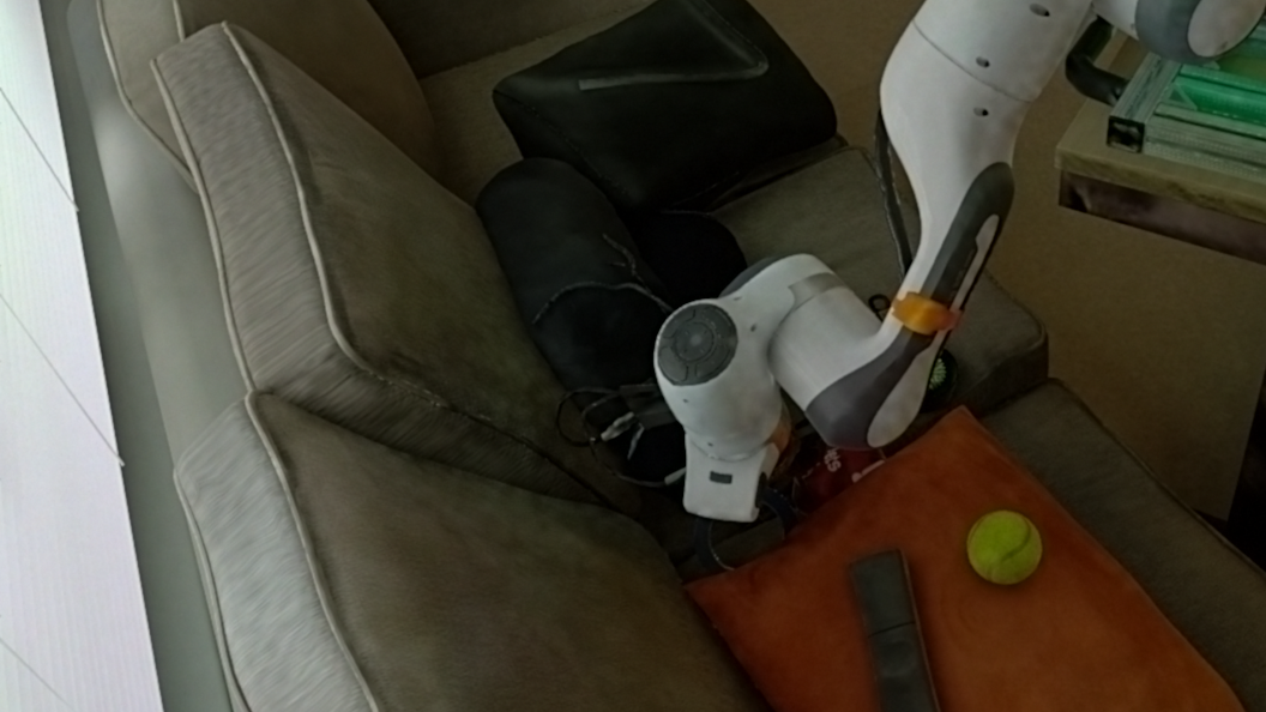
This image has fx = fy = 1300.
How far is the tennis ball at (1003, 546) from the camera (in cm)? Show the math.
Physical size: about 6.3 cm
Edges: (978, 521), (1030, 573)
Size in the image = sqrt((1030 - 978)^2 + (573 - 521)^2) = 74 px
Depth = focal length * physical size / size in the image = 1300 * 6.3 / 74 = 110.7 cm
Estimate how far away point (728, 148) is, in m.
1.67
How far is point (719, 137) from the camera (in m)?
1.66
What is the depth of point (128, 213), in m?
1.49
